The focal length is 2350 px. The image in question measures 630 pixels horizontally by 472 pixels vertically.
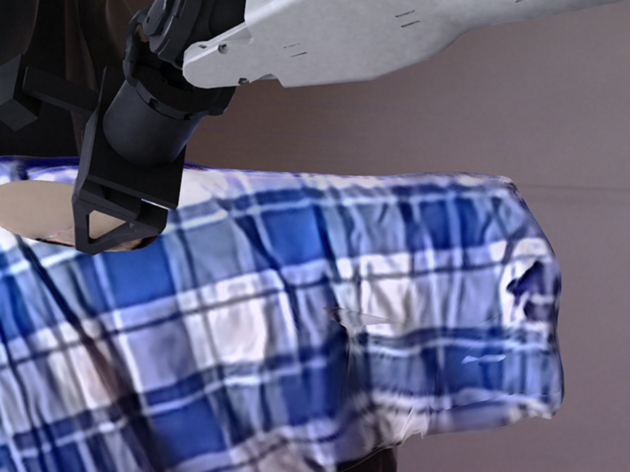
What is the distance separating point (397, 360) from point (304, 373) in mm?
74

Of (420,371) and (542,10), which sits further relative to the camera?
(420,371)

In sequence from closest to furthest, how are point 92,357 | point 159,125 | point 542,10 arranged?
point 542,10 → point 159,125 → point 92,357

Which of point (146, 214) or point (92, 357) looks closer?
point (146, 214)

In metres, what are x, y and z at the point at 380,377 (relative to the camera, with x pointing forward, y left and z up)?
(1.812, -0.050, -0.109)

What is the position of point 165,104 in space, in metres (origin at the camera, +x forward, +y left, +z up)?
(1.539, 0.097, 0.086)

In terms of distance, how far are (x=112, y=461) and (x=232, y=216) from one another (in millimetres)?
203

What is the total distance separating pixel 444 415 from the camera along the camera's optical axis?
1.832 m

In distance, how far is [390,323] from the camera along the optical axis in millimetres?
1774

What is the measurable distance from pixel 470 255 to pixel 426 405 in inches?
5.15

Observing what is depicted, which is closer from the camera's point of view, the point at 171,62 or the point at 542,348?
the point at 171,62

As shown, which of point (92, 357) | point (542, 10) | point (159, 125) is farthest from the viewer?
point (92, 357)

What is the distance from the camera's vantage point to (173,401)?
176.1 cm

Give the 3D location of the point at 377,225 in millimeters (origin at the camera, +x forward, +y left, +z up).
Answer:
(1768, -47, 8)

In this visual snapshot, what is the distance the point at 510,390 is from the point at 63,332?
1.146 feet

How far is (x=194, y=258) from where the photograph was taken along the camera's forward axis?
1.744 metres

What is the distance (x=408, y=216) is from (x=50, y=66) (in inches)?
26.13

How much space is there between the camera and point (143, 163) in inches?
62.44

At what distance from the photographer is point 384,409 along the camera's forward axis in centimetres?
183.5

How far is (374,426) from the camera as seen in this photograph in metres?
1.844

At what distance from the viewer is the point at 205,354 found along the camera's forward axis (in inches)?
69.54

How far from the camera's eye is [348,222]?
5.792ft

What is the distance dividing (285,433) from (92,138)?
13.00 inches
